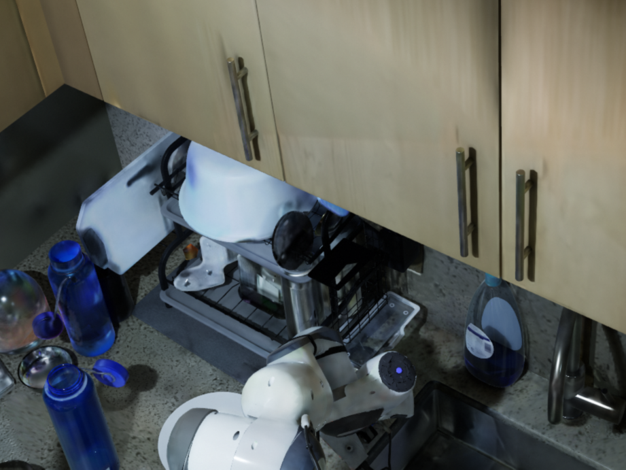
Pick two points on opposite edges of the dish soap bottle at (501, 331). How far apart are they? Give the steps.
Physical size ≈ 11.1 cm
Edge pixels: (464, 331), (523, 331)
Size in the image = 523 - 464 = 59 px
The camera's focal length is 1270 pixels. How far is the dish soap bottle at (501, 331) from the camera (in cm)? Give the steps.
Depth = focal length · physical size / size in the image = 1270 · 11.1 / 59 = 238.9 cm
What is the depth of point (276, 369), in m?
1.746
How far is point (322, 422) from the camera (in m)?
1.817
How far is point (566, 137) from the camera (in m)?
1.587
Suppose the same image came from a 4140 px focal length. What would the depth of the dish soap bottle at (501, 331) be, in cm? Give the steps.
Depth = focal length · physical size / size in the image = 4140 · 11.1 / 59 = 778.9 cm
